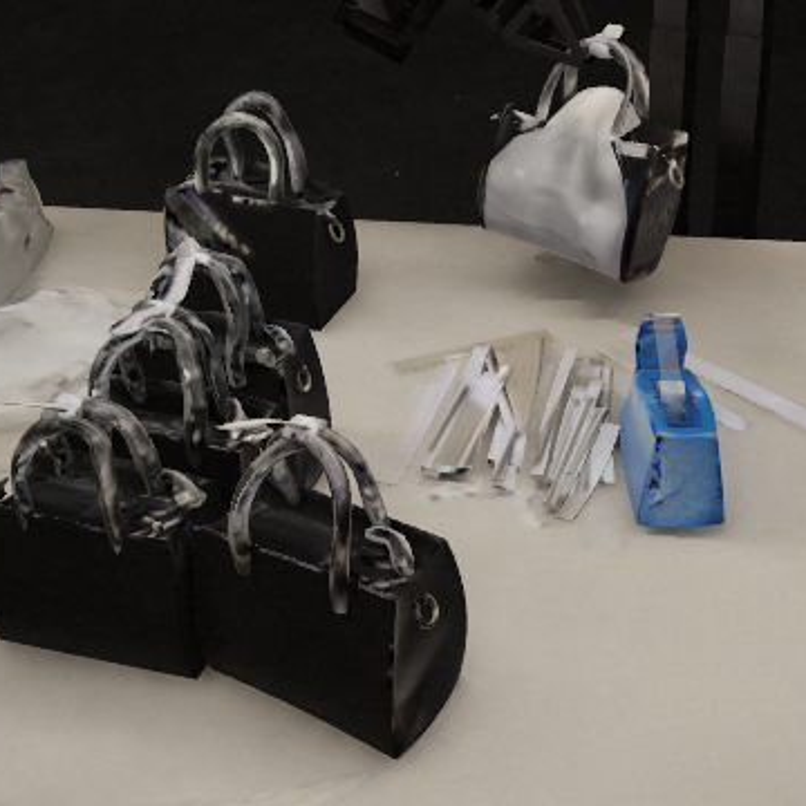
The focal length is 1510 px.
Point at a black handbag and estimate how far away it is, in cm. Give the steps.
Pixel: (359, 657)
Endpoints: (219, 520), (465, 641)
Span in pixels = √((465 − 219)² + (641 − 520)²) = 274 px
Physical span ≈ 21.4 cm
Distance from the camera = focal length × physical span ÷ span in pixels = 1510 × 21.4 ÷ 274 = 117.9 cm
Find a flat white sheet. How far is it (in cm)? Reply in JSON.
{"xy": [23, 341], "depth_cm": 166.7}
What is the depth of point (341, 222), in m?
1.663
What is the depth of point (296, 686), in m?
1.152
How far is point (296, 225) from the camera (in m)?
1.603
